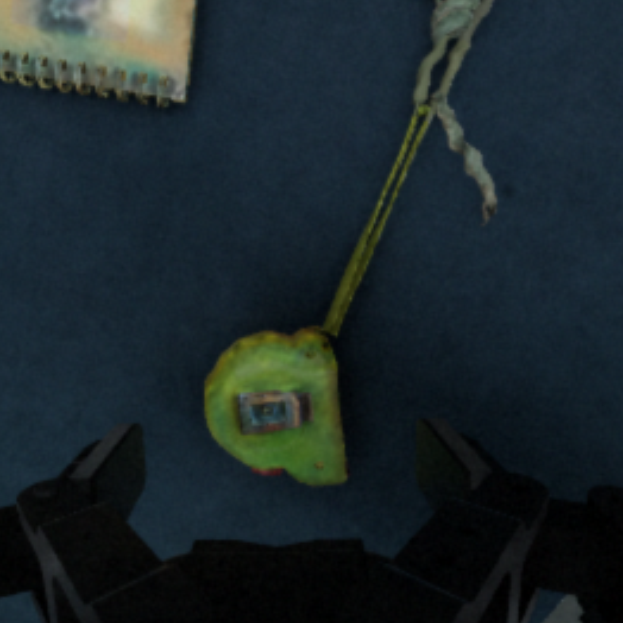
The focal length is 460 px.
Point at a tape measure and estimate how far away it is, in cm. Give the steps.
Pixel: (296, 429)
Endpoints: (263, 331), (281, 473)
Size in pixels = √((281 − 263)² + (473 − 331)²) = 143 px
True size ≈ 7.1 cm
Distance = focal length × true size ÷ size in pixels = 460 × 7.1 ÷ 143 = 22.8 cm
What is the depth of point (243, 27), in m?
0.22
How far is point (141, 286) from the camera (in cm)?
24.5
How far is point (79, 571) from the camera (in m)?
0.07
